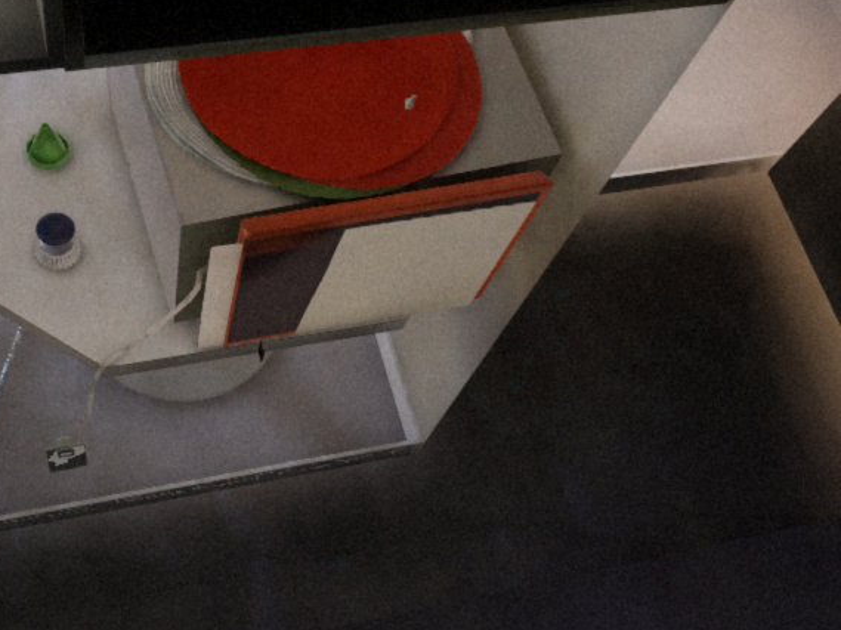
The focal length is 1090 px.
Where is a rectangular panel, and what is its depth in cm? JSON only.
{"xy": [383, 253], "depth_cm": 151.4}
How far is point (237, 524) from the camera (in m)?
2.318
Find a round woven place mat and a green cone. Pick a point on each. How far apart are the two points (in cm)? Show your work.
Round woven place mat: pixel (169, 101), depth ~ 147.3 cm
Green cone: pixel (40, 154), depth ~ 175.5 cm
Difference across the image ~ 23.4 cm
Depth difference = 175.5 - 147.3 = 28.2 cm
Distance = sqrt(difference across the image**2 + depth difference**2) = sqrt(23.4**2 + 28.2**2) = 36.6 cm
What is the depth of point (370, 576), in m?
2.308
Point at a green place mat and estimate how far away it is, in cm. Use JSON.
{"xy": [317, 188], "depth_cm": 143.9}
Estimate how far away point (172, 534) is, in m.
2.291
